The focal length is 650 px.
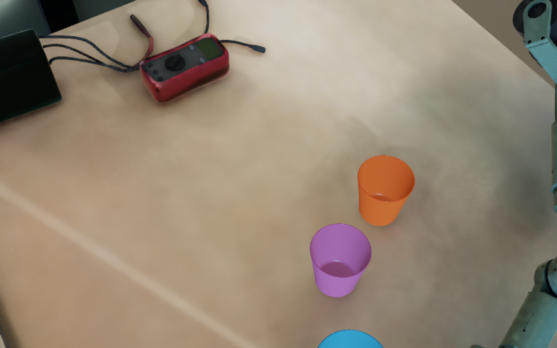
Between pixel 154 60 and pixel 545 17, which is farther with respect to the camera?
pixel 154 60

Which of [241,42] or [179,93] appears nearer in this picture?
[179,93]

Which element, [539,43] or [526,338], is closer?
[526,338]

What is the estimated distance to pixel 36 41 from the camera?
1.00 m

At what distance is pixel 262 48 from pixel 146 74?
214mm

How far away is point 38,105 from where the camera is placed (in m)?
1.05

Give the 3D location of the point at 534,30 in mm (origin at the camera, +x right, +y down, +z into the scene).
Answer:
(316, -177, 799)

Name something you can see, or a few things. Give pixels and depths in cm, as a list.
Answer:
- purple plastic cup (343, 249): 88.2 cm
- orange plastic cup (378, 185): 95.4 cm
- red multimeter (212, 66): 106.0 cm

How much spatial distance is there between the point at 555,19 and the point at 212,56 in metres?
0.53

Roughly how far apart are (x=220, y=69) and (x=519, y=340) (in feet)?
2.03

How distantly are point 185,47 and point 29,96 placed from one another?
0.26m

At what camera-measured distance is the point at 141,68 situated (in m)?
1.05

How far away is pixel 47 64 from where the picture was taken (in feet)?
3.28

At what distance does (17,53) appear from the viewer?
98.7cm

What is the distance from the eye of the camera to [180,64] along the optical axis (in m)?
1.05

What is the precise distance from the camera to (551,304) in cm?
76.0

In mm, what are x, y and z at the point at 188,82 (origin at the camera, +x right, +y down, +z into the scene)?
(-147, -149, 1057)

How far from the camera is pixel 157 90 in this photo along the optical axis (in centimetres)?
103.6
